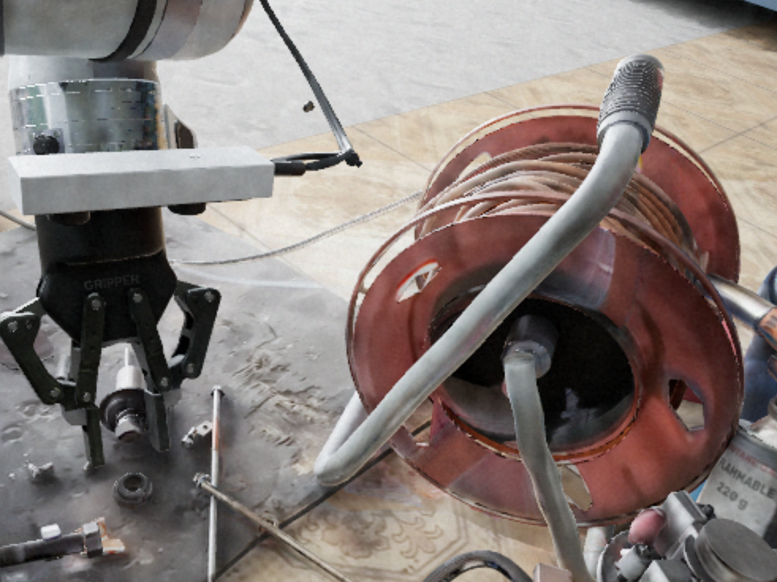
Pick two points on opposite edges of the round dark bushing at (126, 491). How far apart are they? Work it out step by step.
Physical size ≈ 2.5 cm
Edge pixels: (112, 491), (153, 491)
Size in the image = 153 - 112 = 41 px
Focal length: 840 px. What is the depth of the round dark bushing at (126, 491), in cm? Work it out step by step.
Depth = focal length · physical size / size in the image = 840 · 2.5 / 41 = 51.2 cm
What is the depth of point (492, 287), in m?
0.43
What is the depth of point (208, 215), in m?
0.86
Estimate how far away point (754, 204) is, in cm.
112.7
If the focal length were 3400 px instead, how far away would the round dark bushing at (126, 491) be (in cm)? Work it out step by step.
Depth = focal length · physical size / size in the image = 3400 · 2.5 / 41 = 207.3 cm
